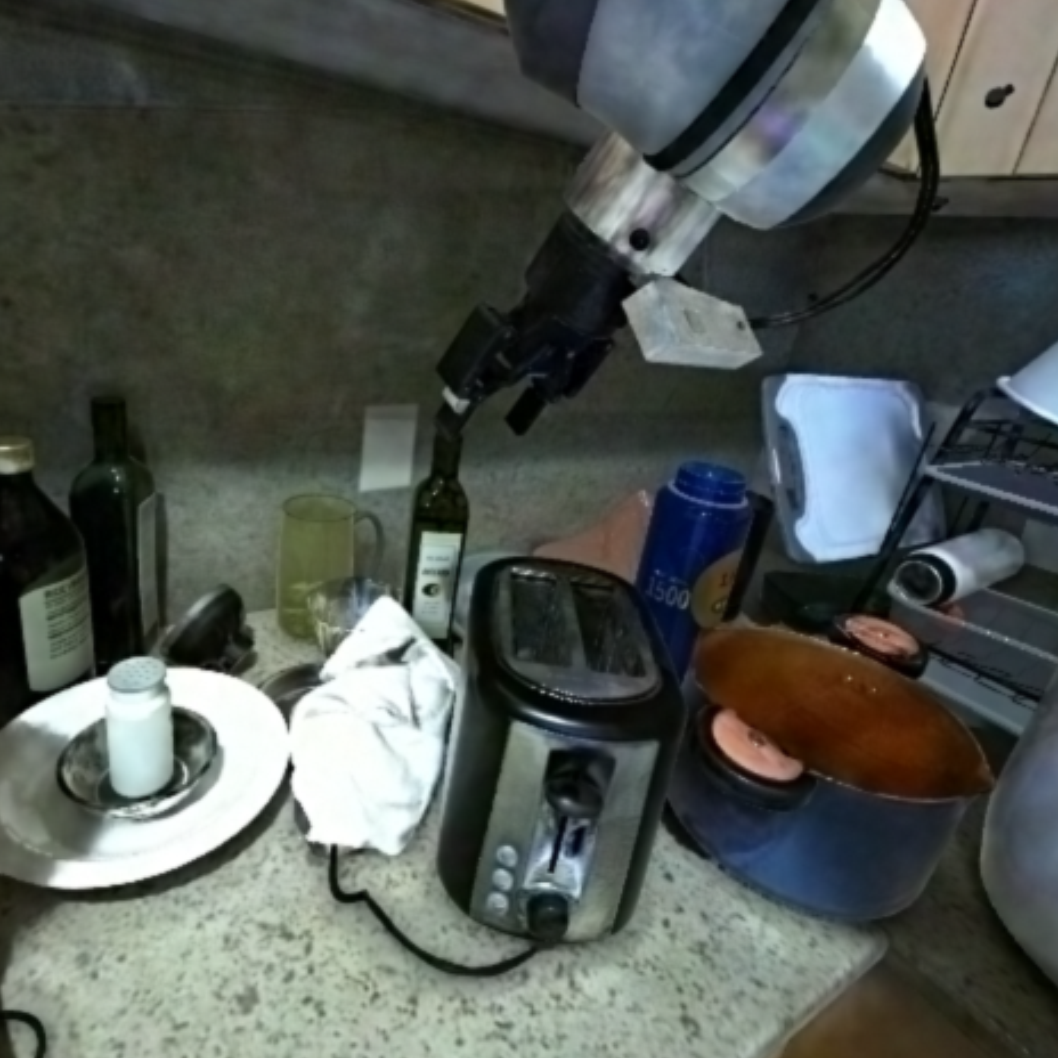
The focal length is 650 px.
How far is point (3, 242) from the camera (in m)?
0.546
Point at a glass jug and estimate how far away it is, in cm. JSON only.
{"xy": [311, 536], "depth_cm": 70.6}
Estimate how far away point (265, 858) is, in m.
0.487
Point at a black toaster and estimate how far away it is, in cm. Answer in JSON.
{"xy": [564, 833], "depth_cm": 41.0}
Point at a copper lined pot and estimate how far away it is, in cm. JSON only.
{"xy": [835, 790], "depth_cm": 45.7}
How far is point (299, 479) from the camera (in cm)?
76.5
